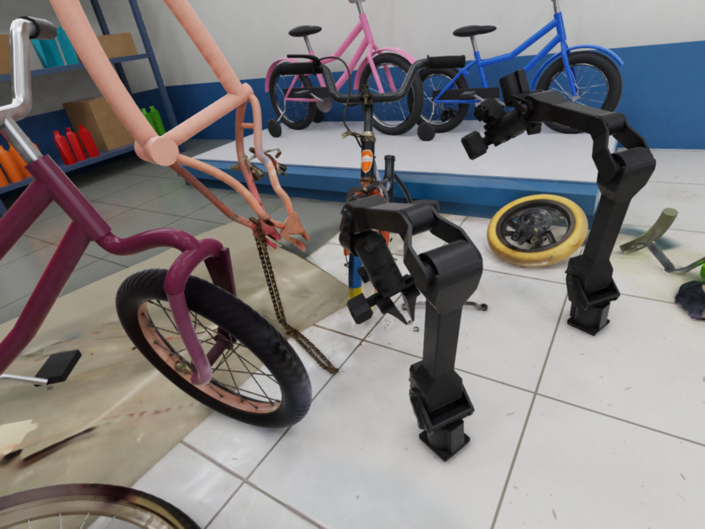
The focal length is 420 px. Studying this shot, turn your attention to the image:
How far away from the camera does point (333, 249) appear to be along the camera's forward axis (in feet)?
4.70

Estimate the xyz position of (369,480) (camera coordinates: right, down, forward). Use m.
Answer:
(0.028, 0.359, 0.697)

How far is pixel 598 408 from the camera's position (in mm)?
756

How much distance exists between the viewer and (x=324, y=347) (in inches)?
39.44

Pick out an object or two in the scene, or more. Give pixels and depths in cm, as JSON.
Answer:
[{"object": "magenta bike", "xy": [193, 382], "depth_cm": 69.0}, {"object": "yellow tire wheel", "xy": [549, 254], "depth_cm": 113.5}, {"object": "small black bicycle", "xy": [373, 177], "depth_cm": 105.8}, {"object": "bicycle wheel", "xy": [127, 502], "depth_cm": 64.0}, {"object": "rusty brown chain", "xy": [332, 368], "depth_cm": 92.5}]

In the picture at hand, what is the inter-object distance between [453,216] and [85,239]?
1206 millimetres

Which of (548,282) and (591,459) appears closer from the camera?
(591,459)

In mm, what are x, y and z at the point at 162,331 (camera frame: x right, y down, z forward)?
(-519, 183, 1146)

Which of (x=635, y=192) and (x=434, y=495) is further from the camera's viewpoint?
(x=635, y=192)

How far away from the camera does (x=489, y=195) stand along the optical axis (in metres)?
1.40

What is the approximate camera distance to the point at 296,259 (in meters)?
1.40

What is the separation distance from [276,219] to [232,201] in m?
0.40

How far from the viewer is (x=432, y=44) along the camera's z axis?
7.077ft

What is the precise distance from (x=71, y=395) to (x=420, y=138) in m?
1.68

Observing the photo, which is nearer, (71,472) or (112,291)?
(71,472)

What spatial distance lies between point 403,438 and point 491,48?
194.4 centimetres

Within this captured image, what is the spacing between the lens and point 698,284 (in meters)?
0.96

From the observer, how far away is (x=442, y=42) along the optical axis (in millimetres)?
2125
